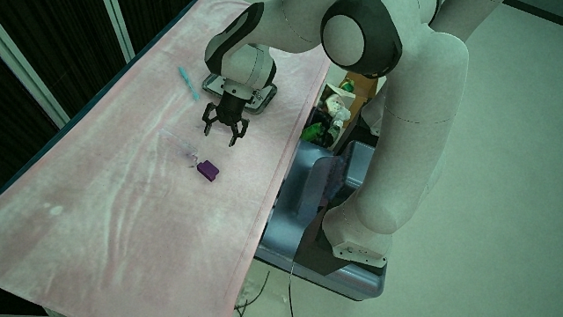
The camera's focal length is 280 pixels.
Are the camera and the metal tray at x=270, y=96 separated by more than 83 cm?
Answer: yep
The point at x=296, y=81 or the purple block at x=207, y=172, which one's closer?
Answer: purple block at x=207, y=172
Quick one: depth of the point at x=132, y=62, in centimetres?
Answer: 108.0
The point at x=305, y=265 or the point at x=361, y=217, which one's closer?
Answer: point at x=361, y=217
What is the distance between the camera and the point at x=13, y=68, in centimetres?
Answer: 92.8
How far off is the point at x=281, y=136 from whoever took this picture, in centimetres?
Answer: 102.4
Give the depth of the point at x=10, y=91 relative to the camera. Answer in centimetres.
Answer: 98.0
